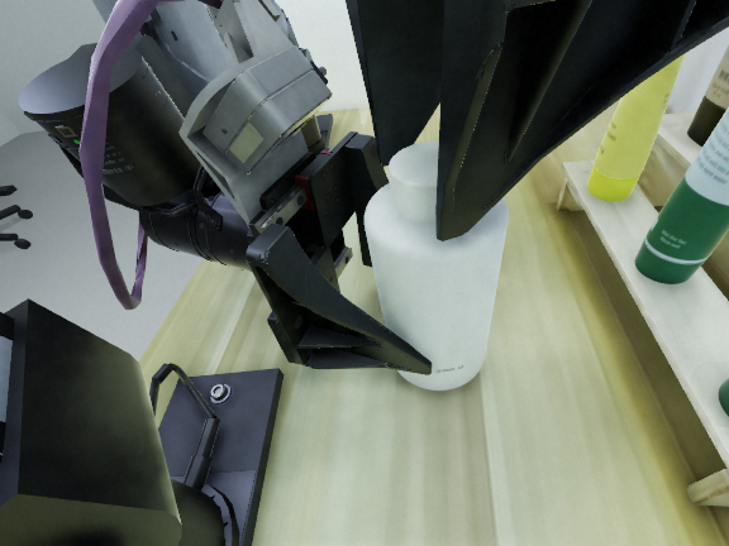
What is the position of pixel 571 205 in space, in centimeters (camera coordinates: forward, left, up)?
(32.4, -20.8, 6.8)

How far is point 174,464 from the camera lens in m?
0.213

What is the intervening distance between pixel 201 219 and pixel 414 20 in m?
0.159

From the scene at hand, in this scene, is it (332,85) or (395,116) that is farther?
(332,85)

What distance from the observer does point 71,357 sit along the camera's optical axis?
111 millimetres

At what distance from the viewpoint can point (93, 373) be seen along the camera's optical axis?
0.114 m

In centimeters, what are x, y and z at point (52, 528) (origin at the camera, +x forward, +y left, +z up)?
(8.0, 6.7, -5.6)

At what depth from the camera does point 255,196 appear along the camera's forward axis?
17.0 centimetres

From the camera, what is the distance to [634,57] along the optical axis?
0.304 feet

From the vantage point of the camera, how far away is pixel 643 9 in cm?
8.8

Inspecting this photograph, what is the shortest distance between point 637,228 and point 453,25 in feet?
0.822

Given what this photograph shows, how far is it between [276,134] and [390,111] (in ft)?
0.196

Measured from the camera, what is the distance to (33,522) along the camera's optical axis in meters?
0.076

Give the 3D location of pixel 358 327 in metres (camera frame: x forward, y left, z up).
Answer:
(0.179, 0.002, -0.029)

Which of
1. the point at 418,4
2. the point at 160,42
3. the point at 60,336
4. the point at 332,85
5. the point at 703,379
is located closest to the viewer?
the point at 60,336

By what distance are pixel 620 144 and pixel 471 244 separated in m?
0.194

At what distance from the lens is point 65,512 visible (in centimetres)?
7.9

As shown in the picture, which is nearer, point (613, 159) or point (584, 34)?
point (584, 34)

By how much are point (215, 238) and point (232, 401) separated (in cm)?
10.9

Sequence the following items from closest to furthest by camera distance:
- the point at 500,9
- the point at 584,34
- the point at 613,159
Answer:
the point at 500,9 < the point at 584,34 < the point at 613,159

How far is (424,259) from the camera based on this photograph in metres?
0.141

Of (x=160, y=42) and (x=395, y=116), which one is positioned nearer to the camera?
(x=395, y=116)

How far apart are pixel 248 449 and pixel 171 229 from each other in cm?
14.5
